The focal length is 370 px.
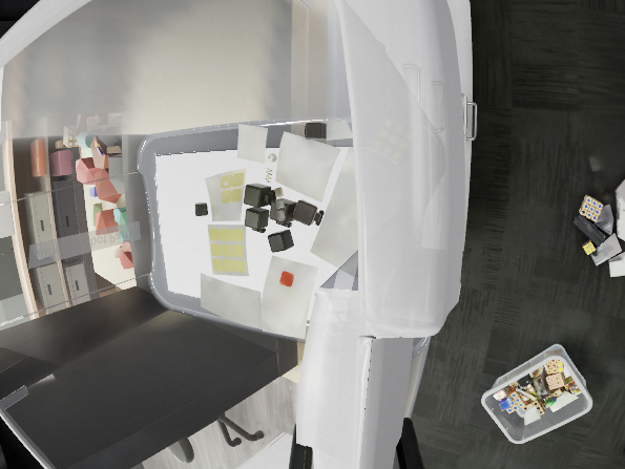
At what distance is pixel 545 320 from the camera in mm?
1014

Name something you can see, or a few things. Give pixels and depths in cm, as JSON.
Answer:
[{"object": "plain grey sheet", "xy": [233, 300], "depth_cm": 43.6}, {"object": "pale sheet", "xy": [306, 160], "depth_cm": 36.0}, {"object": "low clear tub", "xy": [517, 423], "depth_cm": 106.4}]

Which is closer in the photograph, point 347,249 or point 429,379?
point 347,249

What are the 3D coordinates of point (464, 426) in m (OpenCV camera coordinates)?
(0.615, 0.778, 1.255)

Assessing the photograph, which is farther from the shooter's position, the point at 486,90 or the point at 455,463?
the point at 455,463

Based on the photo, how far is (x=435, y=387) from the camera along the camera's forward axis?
131.7 centimetres

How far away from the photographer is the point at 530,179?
0.984 m

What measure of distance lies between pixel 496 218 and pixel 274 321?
3.060 ft

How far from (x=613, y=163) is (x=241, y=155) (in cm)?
105.2

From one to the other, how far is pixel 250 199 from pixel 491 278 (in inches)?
39.85

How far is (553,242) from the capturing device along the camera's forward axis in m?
0.970

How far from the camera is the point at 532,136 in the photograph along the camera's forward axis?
0.957m

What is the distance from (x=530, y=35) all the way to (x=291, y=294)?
3.590 feet

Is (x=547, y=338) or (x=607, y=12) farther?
(x=547, y=338)

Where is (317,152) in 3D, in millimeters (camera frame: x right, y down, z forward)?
(5, -80, 353)

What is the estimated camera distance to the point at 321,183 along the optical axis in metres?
0.356

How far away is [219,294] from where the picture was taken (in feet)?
1.456

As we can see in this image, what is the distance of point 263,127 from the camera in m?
0.372
